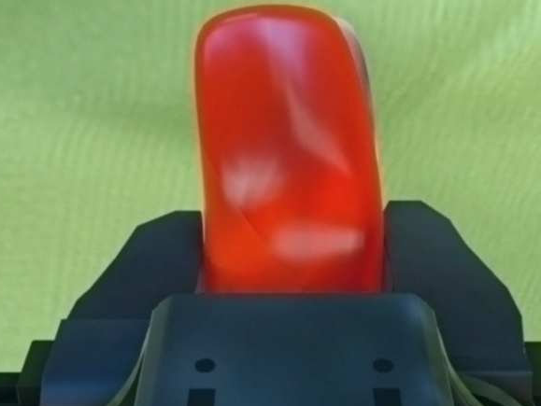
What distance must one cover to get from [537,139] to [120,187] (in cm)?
8.9

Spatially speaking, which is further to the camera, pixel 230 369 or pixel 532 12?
pixel 532 12

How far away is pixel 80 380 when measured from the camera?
12.5 centimetres

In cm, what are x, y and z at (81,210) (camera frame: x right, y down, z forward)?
(-4.1, 0.2, 22.0)

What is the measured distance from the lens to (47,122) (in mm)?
207

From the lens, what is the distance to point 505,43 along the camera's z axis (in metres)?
0.198

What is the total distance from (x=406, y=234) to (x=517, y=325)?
0.029 metres

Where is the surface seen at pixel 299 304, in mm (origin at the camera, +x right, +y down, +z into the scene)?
(3, 10, 99)

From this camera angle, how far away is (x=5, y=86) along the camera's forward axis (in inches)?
7.98

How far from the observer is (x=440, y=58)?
200mm

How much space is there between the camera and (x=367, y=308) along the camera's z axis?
9.9 cm

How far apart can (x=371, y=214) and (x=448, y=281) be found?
16 mm

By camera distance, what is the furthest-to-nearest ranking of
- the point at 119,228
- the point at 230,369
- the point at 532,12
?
the point at 119,228 → the point at 532,12 → the point at 230,369

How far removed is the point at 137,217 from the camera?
8.69 inches

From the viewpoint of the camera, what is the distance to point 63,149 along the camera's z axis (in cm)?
21.2

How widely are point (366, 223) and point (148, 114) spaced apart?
7.2cm

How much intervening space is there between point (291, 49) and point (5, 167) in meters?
0.089

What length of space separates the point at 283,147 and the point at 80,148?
0.078m

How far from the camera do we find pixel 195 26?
0.197m

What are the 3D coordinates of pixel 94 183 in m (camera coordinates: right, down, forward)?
(-0.038, -0.004, 0.216)

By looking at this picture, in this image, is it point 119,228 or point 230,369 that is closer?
point 230,369

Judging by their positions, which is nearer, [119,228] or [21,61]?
[21,61]

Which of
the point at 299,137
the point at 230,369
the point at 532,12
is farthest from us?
the point at 532,12
